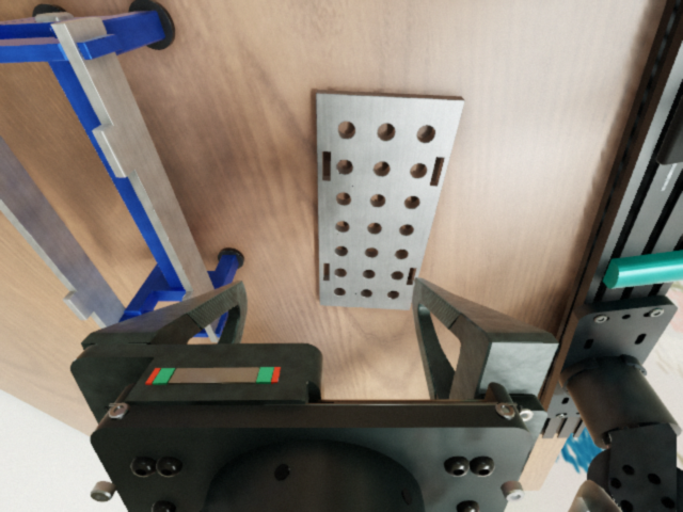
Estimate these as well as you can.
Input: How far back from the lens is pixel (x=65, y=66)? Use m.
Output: approx. 0.149 meters
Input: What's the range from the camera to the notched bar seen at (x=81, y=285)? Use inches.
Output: approx. 7.8 inches
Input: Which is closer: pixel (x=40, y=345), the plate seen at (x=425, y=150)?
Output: the plate seen at (x=425, y=150)
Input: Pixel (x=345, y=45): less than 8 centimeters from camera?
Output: no
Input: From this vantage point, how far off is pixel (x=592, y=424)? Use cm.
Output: approx. 28.3 centimeters
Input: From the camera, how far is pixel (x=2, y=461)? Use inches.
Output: approx. 18.7 inches
